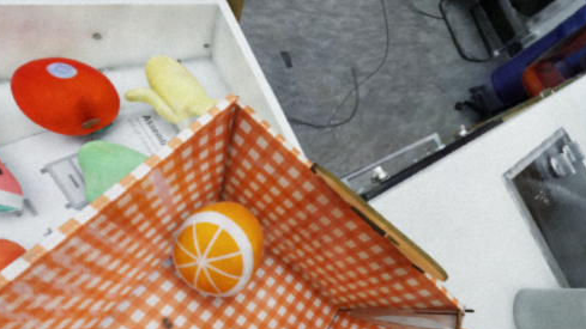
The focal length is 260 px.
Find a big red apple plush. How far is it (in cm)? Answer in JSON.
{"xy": [70, 85], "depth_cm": 24.8}
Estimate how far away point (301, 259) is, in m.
0.189
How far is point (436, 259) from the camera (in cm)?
28.6
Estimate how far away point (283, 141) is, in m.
0.124
